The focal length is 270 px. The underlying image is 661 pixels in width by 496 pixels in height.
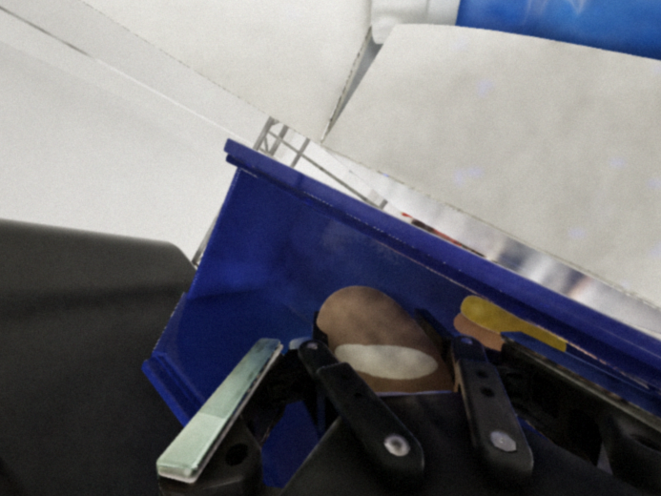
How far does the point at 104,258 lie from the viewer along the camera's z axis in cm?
22.7

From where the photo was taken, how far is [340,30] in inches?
3.47

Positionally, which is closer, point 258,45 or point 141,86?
point 258,45

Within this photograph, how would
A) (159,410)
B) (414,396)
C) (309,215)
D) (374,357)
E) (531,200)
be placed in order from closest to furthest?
(531,200) < (414,396) < (374,357) < (159,410) < (309,215)

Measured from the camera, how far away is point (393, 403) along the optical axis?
0.282 feet

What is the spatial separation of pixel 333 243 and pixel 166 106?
29.68 inches

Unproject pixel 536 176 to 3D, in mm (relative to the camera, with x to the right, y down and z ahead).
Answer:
(48, -17, 66)

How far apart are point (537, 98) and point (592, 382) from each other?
8.7 centimetres

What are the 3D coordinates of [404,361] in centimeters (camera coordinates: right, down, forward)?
(3.2, 4.9, 11.7)

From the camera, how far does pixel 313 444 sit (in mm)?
138

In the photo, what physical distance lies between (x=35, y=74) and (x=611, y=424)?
87.8 cm

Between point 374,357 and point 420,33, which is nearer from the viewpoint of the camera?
point 420,33

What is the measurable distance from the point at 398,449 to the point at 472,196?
6.7 centimetres

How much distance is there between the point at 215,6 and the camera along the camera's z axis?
0.244 ft

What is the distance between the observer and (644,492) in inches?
2.64

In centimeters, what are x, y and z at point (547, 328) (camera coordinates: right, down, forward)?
(6.0, 2.3, 7.7)

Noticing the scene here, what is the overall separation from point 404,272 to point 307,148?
40.11 inches

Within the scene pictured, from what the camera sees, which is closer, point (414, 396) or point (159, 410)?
point (414, 396)

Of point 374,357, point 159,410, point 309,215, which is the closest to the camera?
point 374,357

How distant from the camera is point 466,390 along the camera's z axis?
83mm

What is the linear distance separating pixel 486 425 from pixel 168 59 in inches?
35.44

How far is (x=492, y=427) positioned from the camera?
0.069 m

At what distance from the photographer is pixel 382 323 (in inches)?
4.88
